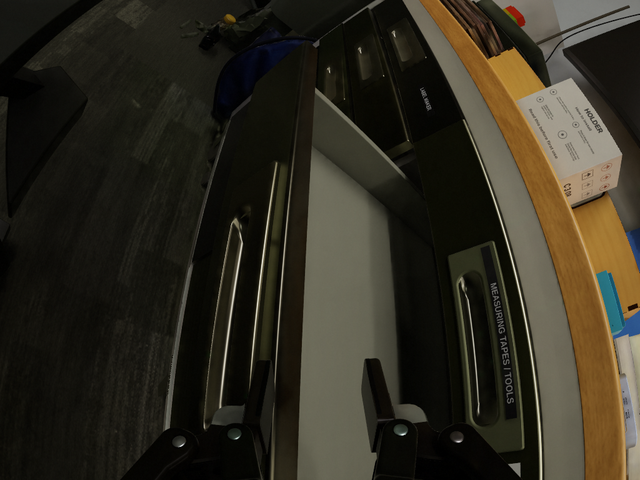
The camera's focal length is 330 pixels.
| range delta the spot at pixel (94, 92) minus the closed drawer at (420, 88) | 382 millimeters |
| the spot at pixel (497, 8) depth (from camera) | 685 millimeters |
| the spot at pixel (195, 185) depth from viewpoint | 1108 millimeters |
